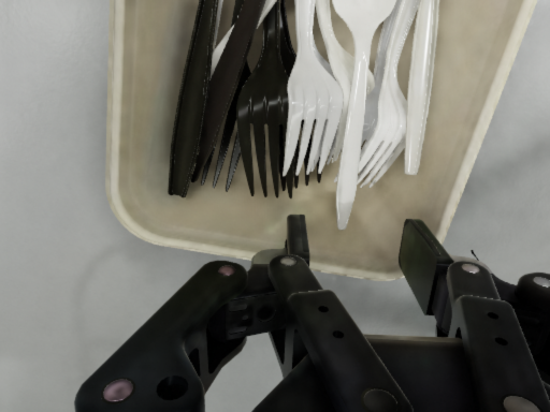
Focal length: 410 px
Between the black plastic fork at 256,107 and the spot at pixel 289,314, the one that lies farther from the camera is the black plastic fork at 256,107.
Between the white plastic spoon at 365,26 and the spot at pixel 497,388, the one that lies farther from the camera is the white plastic spoon at 365,26.
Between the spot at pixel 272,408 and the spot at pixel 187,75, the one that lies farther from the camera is the spot at pixel 187,75.
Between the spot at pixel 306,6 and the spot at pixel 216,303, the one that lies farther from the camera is the spot at pixel 306,6.
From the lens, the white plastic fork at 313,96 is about 17 cm away.
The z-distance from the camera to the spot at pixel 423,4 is 18 cm.
